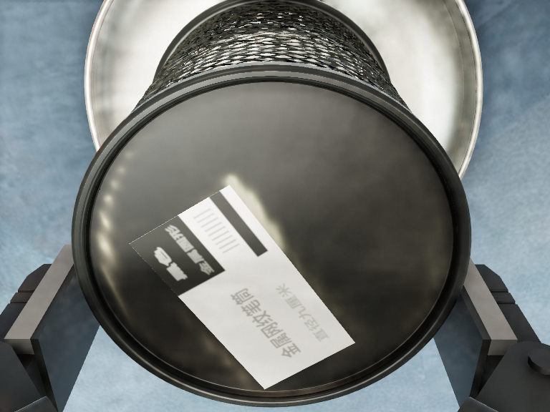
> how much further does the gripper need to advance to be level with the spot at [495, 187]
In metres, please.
Something like 0.070 metres.
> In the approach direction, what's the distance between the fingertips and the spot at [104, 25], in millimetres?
About 61 millimetres, forward only.
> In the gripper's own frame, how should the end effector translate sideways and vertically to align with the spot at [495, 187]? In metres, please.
The in-plane displacement from the gripper axis to the spot at [495, 187] amounts to 0.091 metres to the right and 0.013 metres down.
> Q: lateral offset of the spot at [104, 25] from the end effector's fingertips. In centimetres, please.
Around 5.3 centimetres to the left.
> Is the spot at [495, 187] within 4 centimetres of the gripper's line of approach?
no
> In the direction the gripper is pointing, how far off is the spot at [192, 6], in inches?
Around 2.7 inches forward.
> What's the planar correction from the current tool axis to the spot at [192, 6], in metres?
Move the gripper 0.025 metres to the left and 0.056 metres up.
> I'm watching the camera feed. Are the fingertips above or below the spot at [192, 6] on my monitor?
In the photo, the fingertips are below the spot at [192, 6].
